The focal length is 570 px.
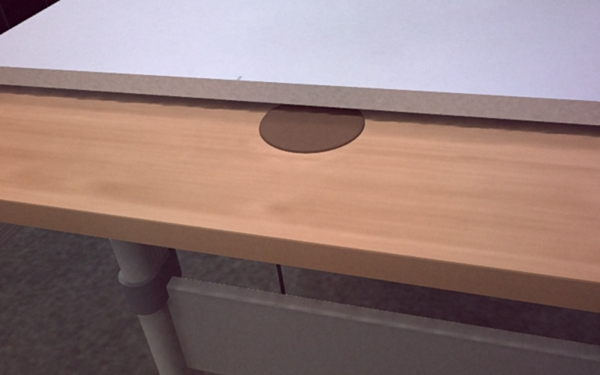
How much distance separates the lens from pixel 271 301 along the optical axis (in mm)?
541

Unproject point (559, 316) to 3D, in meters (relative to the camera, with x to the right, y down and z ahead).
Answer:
(0.441, 0.218, 0.975)

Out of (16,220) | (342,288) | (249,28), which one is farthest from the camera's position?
(342,288)

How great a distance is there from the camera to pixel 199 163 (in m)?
0.29

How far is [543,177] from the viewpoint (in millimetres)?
263

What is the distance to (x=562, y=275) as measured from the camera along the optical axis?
0.706 ft

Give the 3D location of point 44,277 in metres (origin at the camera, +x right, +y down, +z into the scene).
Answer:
(-0.512, 0.181, 1.152)

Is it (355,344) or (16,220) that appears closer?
(16,220)

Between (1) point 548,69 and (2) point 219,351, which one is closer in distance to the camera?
(1) point 548,69

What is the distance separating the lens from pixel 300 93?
317 millimetres

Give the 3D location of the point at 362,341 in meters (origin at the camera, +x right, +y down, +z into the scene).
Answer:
(0.058, 0.143, 0.533)

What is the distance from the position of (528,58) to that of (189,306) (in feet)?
1.31

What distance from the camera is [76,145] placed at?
32.0cm

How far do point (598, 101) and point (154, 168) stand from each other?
0.22 meters

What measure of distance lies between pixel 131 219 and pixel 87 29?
20.6cm

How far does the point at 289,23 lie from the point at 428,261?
0.722 ft

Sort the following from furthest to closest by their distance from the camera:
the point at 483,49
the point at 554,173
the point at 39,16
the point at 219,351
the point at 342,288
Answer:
the point at 342,288, the point at 219,351, the point at 39,16, the point at 483,49, the point at 554,173

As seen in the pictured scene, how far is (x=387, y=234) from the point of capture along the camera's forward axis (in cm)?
24.1

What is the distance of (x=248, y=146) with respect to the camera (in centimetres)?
30.5

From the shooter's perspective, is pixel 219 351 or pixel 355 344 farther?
pixel 219 351

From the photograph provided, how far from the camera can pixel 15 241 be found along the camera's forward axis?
1.25m

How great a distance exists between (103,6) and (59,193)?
0.22 meters

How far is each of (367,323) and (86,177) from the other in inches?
12.11
